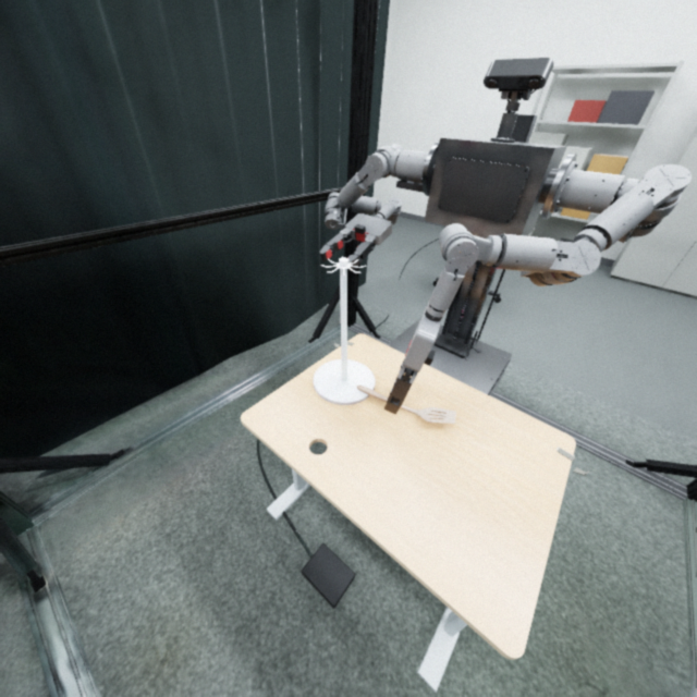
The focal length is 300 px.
### Estimate the real-world distance between the beige slotted spatula at (448,418) and the white utensil stand at (329,383). In cm, please. Return JSON.
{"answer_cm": 38.2}

### How far is it from point (98,653) over to point (569,415)? In cm, please. Return JSON.
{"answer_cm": 227.4}

### Straight-line distance, point (520,459) to point (469,648)? In cm, please. Return JSON.
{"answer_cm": 67.7}

### What's the as-the-crow-flies distance from point (236,603) to point (444,286)? In cm, please. Return JSON.
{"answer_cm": 121.6}

### I want the one farther from the camera, the beige slotted spatula at (448,418) or point (236,603). Return JSON.
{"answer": "point (236,603)"}

### Distance of point (98,653) from the lens? In cm, please. Return JSON.
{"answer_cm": 91.6}

### What distance is point (469,648) from the camera at? In cm, please. Return JSON.
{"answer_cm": 96.2}

